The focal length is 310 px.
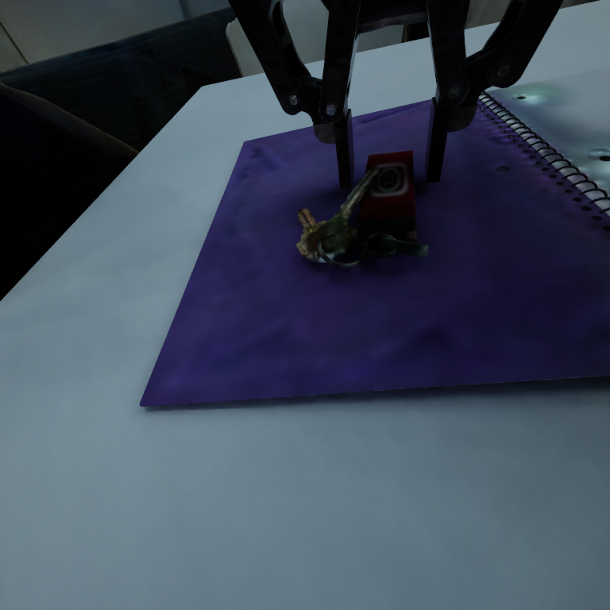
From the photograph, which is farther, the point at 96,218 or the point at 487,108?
the point at 96,218

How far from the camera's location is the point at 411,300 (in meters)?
0.130

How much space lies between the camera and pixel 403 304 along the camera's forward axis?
0.426 ft

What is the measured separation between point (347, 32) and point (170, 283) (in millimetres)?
148

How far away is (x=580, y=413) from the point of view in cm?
9.9

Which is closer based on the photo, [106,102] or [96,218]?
[96,218]

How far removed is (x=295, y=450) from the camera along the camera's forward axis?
0.350 feet

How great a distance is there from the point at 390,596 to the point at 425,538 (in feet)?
0.054

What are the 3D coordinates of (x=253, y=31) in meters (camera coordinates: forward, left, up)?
(0.137, 0.022, 0.120)

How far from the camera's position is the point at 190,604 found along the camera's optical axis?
0.085 metres

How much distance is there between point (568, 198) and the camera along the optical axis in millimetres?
151

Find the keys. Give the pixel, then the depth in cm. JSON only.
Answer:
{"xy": [395, 195], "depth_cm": 16.7}

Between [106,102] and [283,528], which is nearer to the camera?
[283,528]

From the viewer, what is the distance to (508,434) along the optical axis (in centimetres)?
9.8

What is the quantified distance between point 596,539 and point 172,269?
0.677 ft

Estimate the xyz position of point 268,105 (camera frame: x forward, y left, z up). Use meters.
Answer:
(0.380, 0.044, 0.243)

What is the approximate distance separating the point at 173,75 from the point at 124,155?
118.7cm

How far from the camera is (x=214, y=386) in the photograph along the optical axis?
123 millimetres
